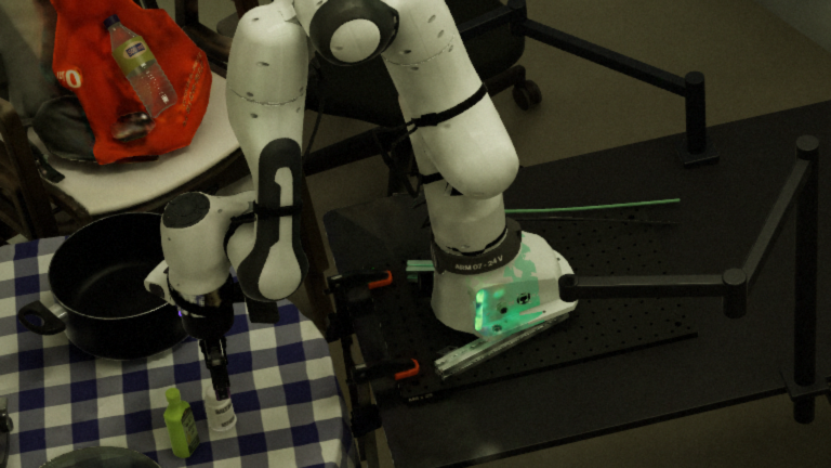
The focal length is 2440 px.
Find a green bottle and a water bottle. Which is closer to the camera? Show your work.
Green bottle: pixel (177, 419), depth: about 360.1 cm
Water bottle: pixel (126, 56), depth: about 447.2 cm
Depths: 360.1 < 447.2
Closer: green bottle
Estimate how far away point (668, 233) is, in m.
3.850
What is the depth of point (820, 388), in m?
3.560
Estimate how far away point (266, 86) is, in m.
3.265
